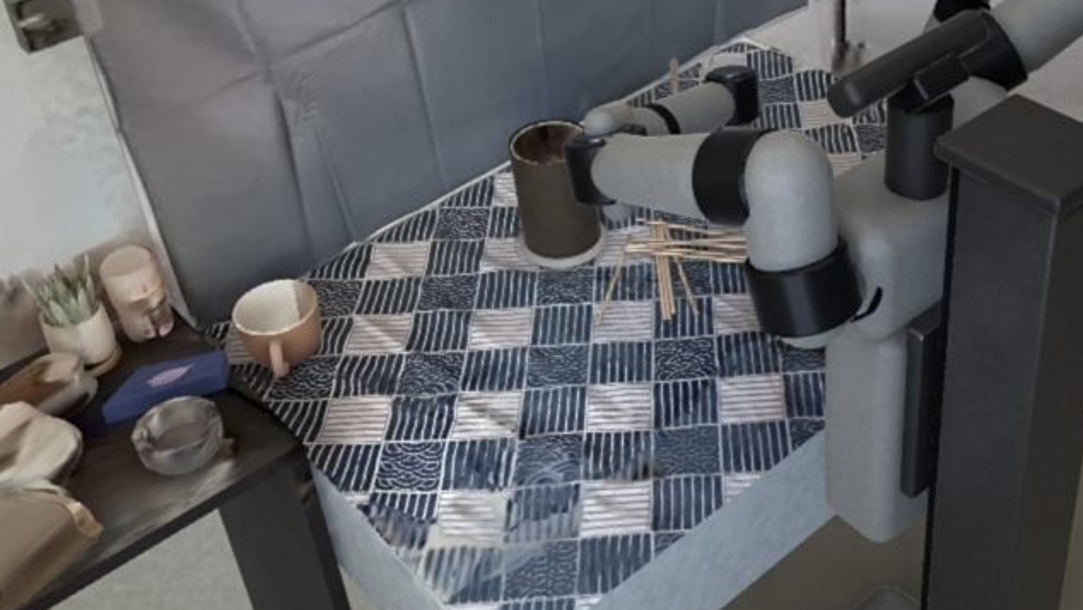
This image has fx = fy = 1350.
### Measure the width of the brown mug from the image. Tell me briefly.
Just about 0.10 m.

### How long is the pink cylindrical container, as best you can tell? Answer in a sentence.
I'd put the pink cylindrical container at 0.12 m.

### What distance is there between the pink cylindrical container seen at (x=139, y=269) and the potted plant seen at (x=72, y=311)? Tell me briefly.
Around 0.09 m, point to point.

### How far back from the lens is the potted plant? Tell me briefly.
Close to 1.52 m.

